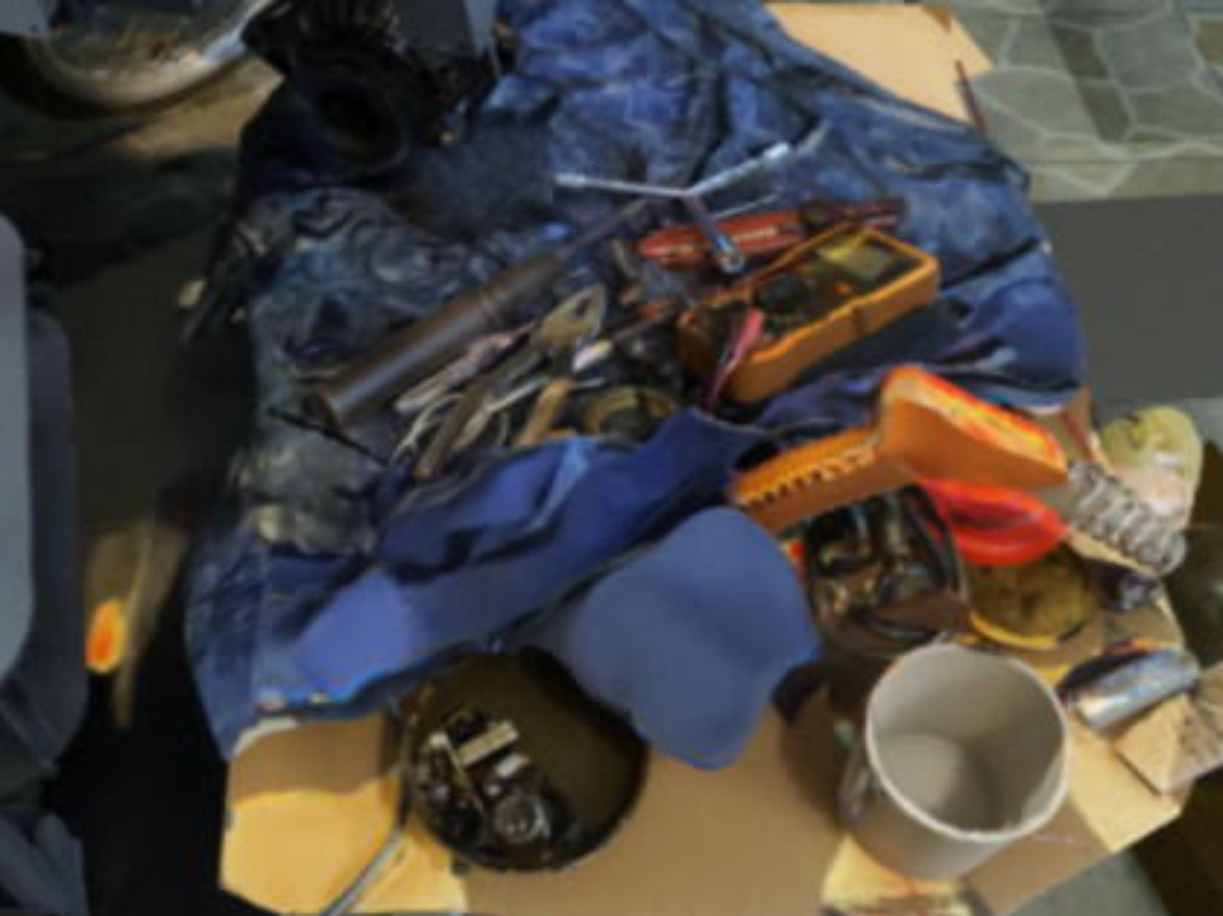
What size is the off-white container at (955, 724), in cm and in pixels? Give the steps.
Physical span ≈ 11.1 cm
Edge pixels: (925, 880), (996, 649)
Span in the image = √((996 − 925)² + (880 − 649)²) = 242 px
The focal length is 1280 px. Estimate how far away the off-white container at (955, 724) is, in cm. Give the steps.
Distance from the camera = focal length × physical span / span in the image = 1280 × 11.1 / 242 = 58.7 cm
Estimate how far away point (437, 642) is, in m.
0.636
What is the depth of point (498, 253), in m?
0.858
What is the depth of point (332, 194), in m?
0.899
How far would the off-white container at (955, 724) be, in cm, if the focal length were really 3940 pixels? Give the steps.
Distance from the camera = focal length × physical span / span in the image = 3940 × 11.1 / 242 = 180.7 cm
